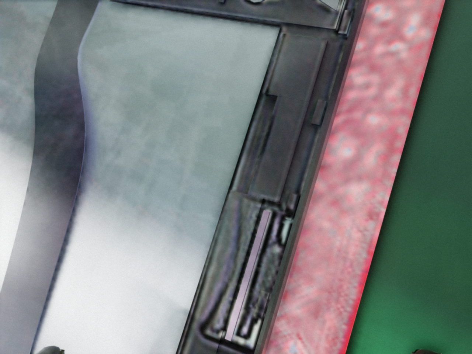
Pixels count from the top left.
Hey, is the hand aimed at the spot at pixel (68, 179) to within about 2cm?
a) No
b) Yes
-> a
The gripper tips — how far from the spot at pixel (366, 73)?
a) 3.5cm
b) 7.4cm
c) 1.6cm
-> b
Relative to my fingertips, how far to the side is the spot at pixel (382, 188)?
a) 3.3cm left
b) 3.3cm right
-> b
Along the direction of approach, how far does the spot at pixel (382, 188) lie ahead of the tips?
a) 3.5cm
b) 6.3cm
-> a
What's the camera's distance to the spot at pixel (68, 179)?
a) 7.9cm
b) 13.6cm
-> b
